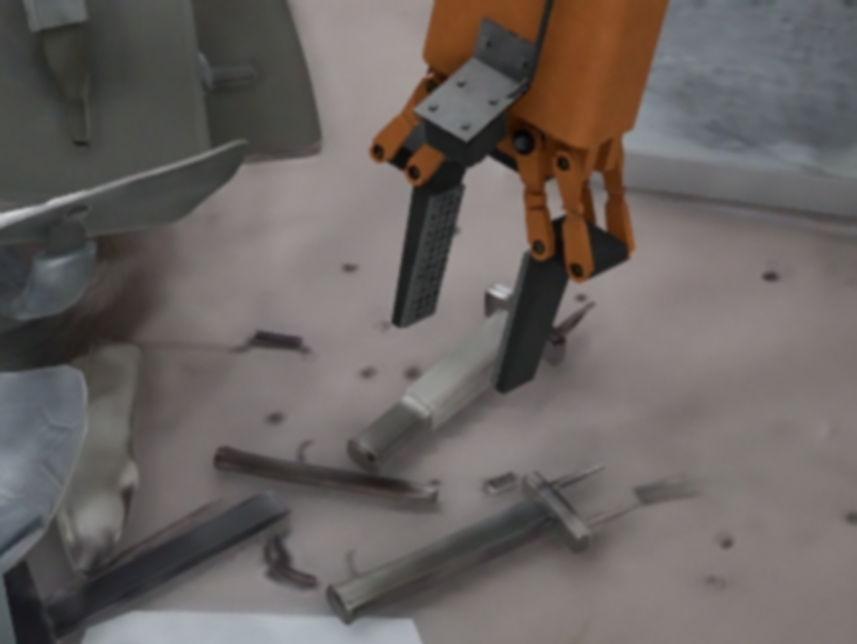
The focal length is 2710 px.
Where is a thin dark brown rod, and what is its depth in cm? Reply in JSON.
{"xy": [342, 478], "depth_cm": 108.9}
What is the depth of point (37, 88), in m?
1.161
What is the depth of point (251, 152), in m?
1.230
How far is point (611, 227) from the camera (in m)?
1.054
